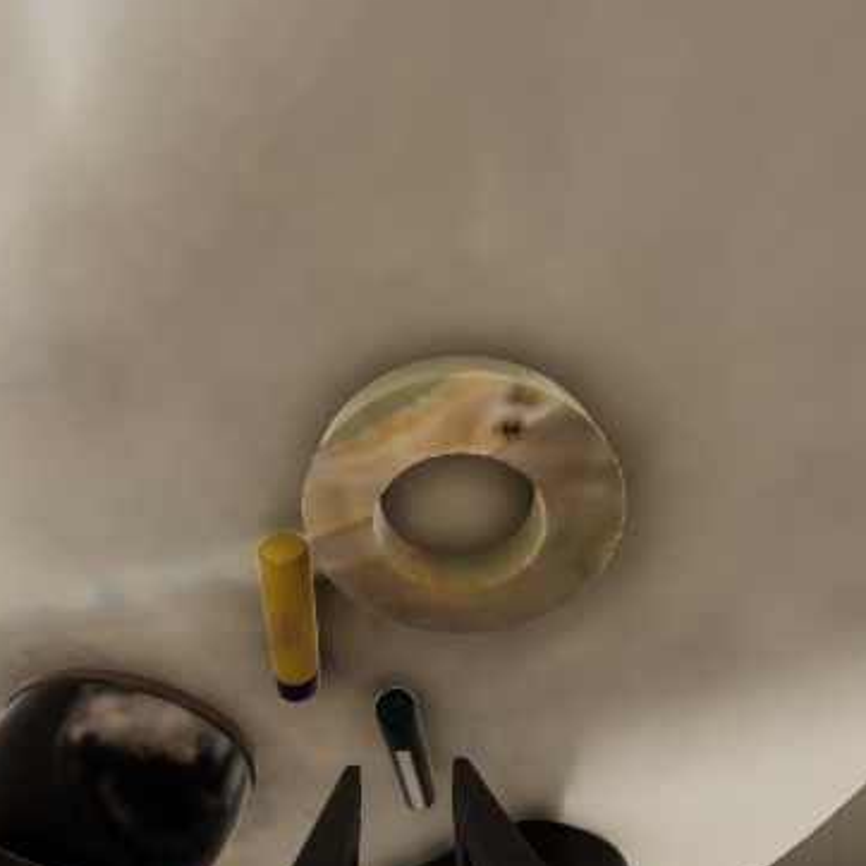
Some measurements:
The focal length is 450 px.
Could you tell me whether the marbled ring at (388, 575) would fit into a gap 90 millimetres wide? Return JSON.
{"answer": true}
Find the distance between the marbled ring at (388, 575) and the camera. (in millimetres) Return JSON.
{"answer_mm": 78}
